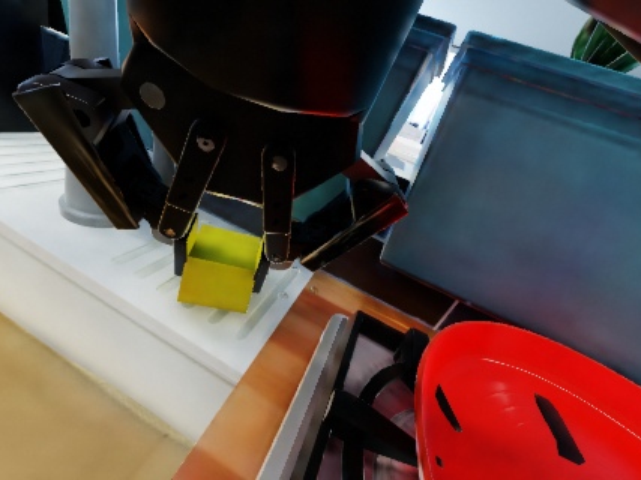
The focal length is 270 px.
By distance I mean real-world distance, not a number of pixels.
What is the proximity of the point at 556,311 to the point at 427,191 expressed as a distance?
0.096 meters

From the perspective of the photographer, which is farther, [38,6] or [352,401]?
[38,6]

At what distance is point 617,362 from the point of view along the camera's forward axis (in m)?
0.161

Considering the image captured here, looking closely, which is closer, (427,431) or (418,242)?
(427,431)

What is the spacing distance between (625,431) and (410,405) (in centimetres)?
10.9

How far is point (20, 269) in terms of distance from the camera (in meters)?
0.168

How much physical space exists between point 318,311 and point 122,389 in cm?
14.9

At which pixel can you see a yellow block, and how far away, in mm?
[207,263], 149 mm

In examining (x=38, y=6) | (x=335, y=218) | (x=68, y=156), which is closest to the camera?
(x=68, y=156)

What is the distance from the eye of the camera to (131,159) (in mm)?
118

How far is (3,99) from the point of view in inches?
8.98

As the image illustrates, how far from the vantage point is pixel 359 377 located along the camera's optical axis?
139 millimetres

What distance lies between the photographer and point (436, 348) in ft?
0.408

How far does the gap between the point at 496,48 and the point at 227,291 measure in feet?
0.562

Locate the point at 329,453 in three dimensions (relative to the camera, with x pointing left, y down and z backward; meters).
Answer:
(-0.003, 0.081, -0.104)

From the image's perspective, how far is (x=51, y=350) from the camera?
19.0cm

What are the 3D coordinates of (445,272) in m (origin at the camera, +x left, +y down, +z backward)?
(-0.073, 0.019, -0.170)

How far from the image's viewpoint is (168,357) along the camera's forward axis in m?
0.150
